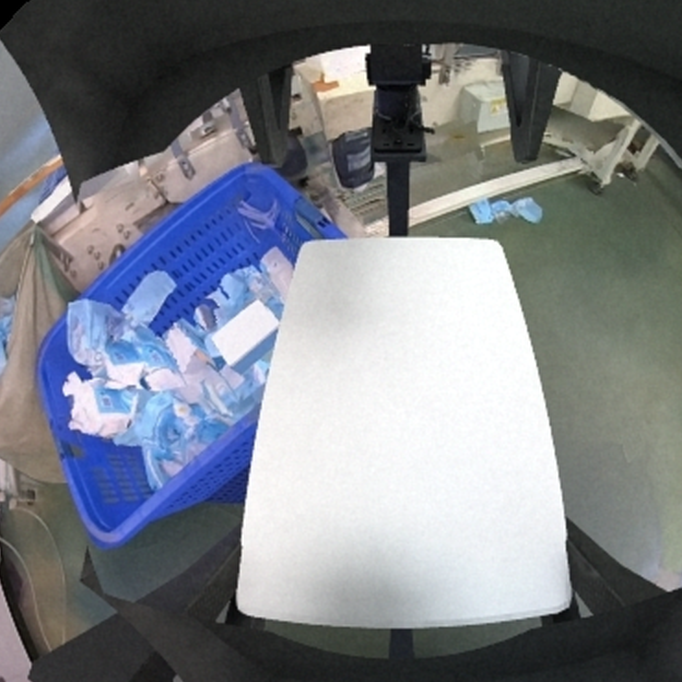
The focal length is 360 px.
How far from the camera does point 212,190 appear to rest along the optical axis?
716mm

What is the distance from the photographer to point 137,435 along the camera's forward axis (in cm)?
71.6

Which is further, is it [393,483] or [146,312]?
[146,312]

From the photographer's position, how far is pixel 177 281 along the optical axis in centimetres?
81.5

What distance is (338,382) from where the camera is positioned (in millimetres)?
105

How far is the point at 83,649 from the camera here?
0.117ft

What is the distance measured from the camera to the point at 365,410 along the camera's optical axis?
3.88 inches

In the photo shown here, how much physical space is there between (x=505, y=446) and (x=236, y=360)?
0.718 meters

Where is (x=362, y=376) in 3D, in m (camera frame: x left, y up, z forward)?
(-0.006, -0.011, 0.105)

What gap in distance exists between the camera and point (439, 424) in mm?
93

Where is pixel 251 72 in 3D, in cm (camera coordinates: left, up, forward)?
(0.4, 1.2, 1.3)

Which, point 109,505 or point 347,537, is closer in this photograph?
point 347,537

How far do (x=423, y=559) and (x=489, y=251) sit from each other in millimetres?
115

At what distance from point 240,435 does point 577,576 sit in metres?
0.493

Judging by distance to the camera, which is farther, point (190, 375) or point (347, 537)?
point (190, 375)

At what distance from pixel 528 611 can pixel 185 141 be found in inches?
35.09

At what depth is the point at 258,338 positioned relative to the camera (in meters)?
0.762
